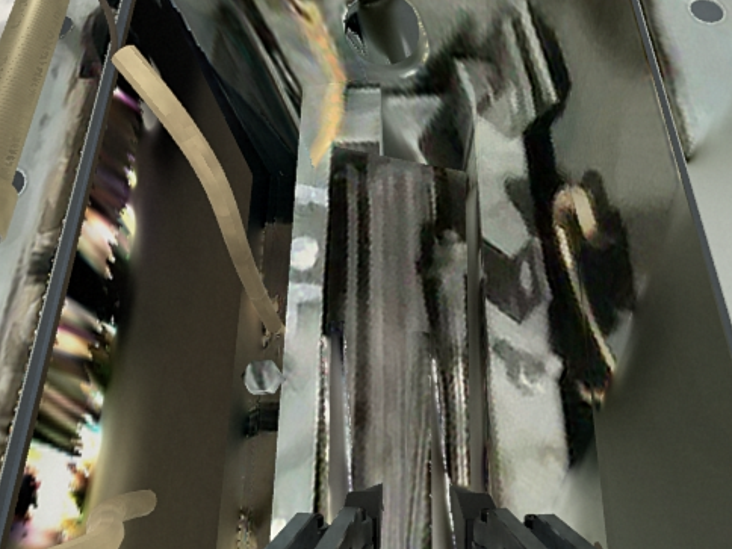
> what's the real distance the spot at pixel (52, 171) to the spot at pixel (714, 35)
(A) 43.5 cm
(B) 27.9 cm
B
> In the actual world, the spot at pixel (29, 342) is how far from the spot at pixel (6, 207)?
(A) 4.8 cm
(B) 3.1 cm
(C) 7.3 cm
A
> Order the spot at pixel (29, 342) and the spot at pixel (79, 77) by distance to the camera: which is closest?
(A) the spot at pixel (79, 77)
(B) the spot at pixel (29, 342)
B
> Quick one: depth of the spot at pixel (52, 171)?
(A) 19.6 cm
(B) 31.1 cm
A
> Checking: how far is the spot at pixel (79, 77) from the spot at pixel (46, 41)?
1.6 cm
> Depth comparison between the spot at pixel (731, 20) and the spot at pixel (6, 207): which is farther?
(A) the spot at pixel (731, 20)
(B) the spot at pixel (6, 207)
A
